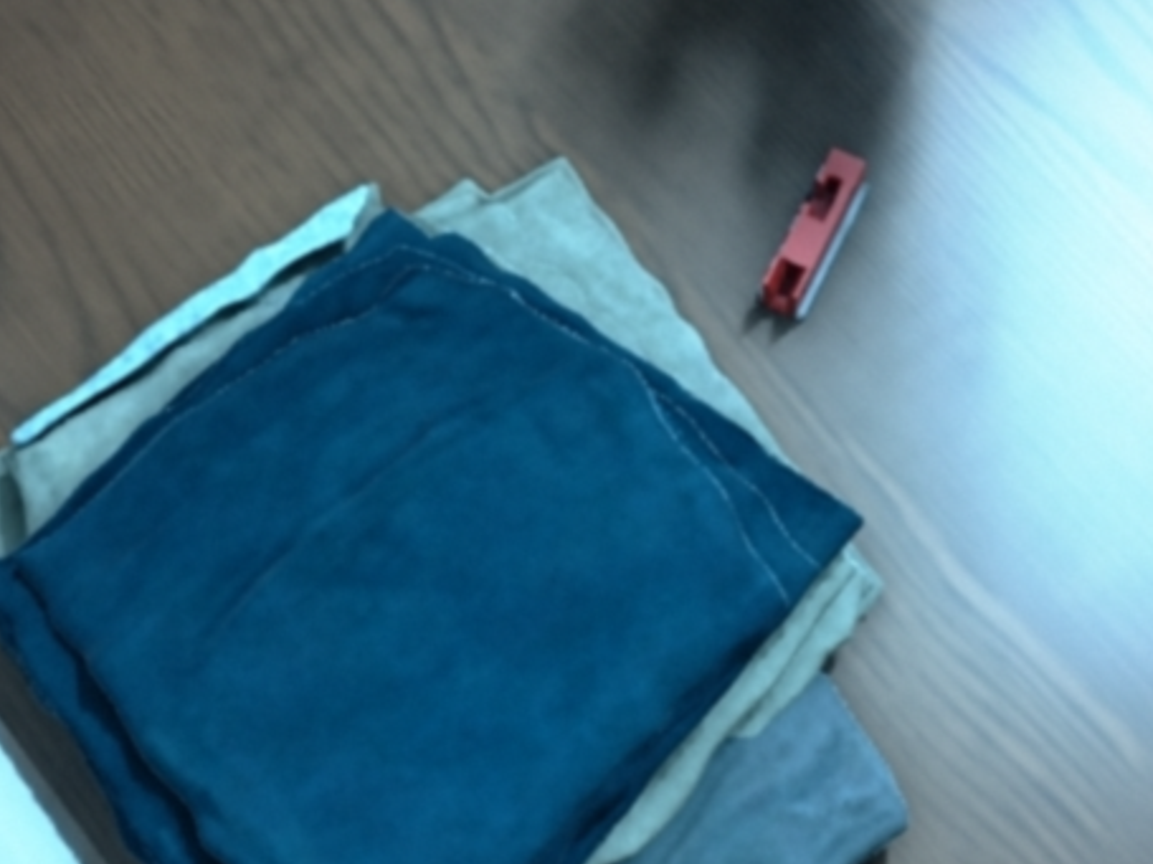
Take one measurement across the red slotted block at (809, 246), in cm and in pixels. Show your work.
True span ≈ 8.4 cm
Endpoints: (776, 314), (855, 157)
Span in pixels = √((855 - 776)² + (314 - 157)²) = 176 px
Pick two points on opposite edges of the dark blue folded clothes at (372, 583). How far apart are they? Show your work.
True span ≈ 25.5 cm
Endpoints: (160, 409), (636, 800)
Span in pixels = √((636 - 160)² + (800 - 409)²) = 616 px
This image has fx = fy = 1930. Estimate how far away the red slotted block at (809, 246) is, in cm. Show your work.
Distance from the camera = focal length × true span / span in pixels = 1930 × 8.4 / 176 = 92.1 cm
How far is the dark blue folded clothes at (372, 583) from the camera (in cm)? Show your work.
Distance from the camera = focal length × true span / span in pixels = 1930 × 25.5 / 616 = 79.9 cm
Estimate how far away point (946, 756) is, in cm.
83.6
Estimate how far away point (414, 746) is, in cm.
72.4
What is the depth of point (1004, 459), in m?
0.888
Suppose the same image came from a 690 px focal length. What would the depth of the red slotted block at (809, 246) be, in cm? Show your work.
Distance from the camera = focal length × true span / span in pixels = 690 × 8.4 / 176 = 32.9 cm
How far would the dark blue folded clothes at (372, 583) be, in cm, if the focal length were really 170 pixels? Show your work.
Distance from the camera = focal length × true span / span in pixels = 170 × 25.5 / 616 = 7.0 cm
